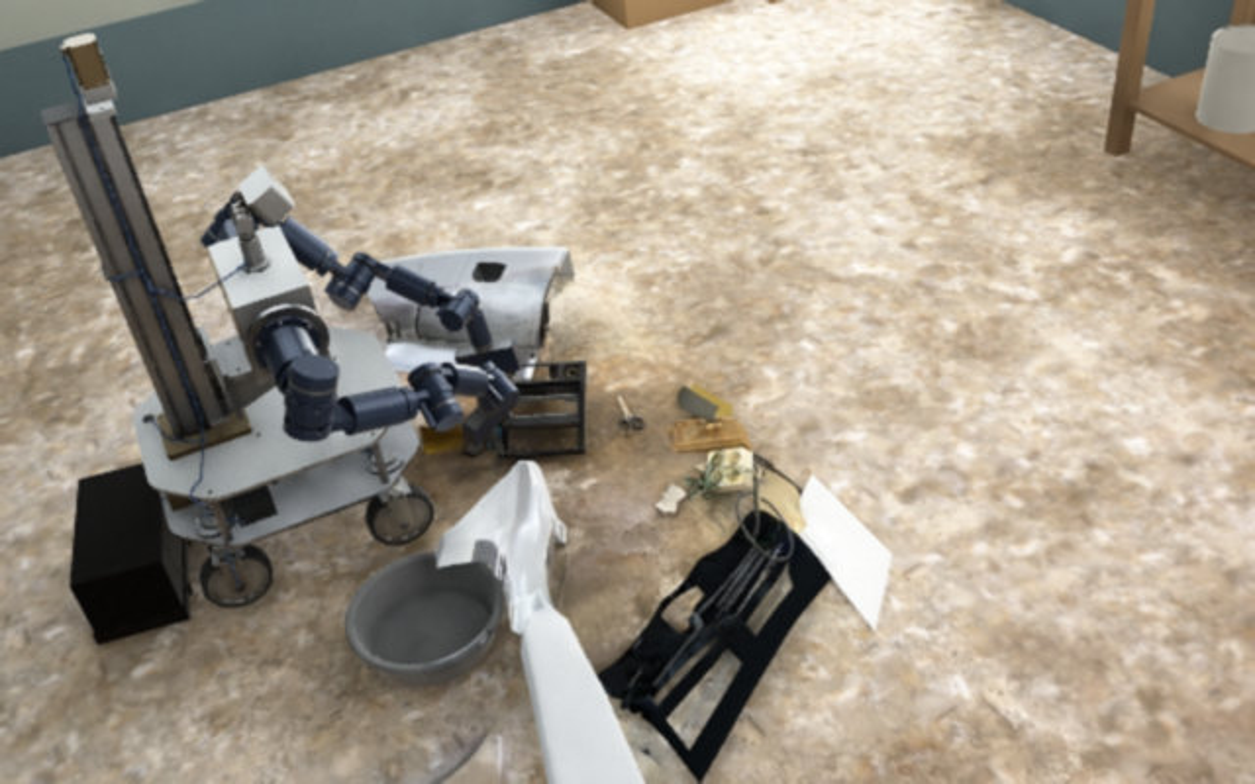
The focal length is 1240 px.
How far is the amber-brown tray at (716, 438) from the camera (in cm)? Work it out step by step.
True size ≈ 21.5 cm
Edges: (666, 434), (747, 434)
Size in the image = 747 - 666 = 81 px
Depth = focal length · true size / size in the image = 1240 · 21.5 / 81 = 329.1 cm
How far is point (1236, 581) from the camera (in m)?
2.719
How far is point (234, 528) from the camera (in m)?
2.771
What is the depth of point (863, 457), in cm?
315.0
